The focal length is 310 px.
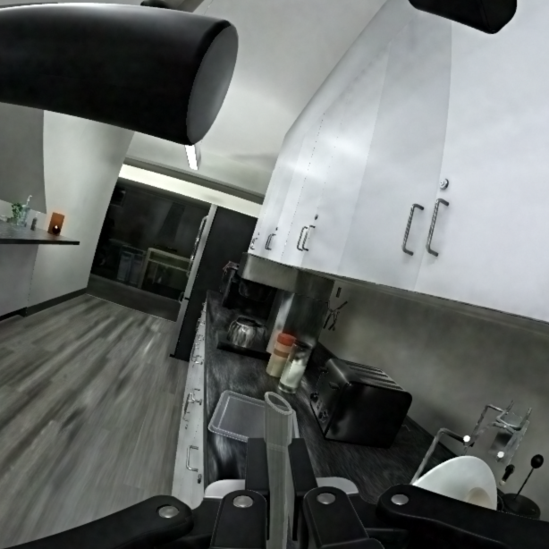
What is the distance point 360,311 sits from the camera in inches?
54.51

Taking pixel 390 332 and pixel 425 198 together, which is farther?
pixel 390 332

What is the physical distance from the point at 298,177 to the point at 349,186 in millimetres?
933

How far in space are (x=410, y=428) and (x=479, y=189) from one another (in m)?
0.71

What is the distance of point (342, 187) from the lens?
3.710 ft

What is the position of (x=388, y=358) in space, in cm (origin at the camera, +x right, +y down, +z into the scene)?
(42.3, 31.1, 107.7)

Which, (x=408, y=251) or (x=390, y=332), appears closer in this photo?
(x=408, y=251)

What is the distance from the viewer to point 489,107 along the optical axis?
0.44 m

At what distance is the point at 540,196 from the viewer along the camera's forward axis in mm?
321

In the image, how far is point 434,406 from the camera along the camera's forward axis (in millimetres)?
780

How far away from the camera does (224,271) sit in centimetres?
149.1

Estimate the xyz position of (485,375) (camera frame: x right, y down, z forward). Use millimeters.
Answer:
(542, 258, 647)

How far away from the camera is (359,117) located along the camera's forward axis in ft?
3.69

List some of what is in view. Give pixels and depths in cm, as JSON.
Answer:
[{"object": "toaster", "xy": [378, 409], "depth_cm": 79.4}, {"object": "dish rack", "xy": [473, 438], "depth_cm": 16.7}, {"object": "wall cupboard door", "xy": [370, 246], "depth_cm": 80.3}]

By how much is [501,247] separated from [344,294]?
3.995 ft

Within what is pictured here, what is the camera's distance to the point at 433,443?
0.19 m

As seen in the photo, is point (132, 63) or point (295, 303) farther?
point (295, 303)

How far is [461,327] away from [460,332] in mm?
14
